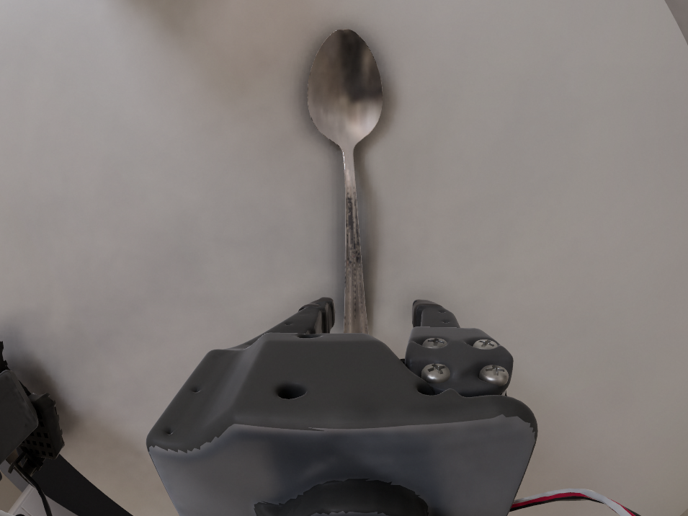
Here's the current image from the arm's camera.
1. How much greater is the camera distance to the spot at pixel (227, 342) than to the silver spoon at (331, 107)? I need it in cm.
approx. 3.2 centimetres
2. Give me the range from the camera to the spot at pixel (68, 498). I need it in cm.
approx. 59.2 centimetres
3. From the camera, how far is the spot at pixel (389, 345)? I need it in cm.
approx. 17.7 centimetres
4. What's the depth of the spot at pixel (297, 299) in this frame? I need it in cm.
approx. 16.9 centimetres
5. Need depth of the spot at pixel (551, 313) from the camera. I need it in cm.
approx. 17.5 centimetres
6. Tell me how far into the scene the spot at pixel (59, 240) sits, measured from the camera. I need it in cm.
approx. 15.9 centimetres
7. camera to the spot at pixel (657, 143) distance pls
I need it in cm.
approx. 14.8 centimetres
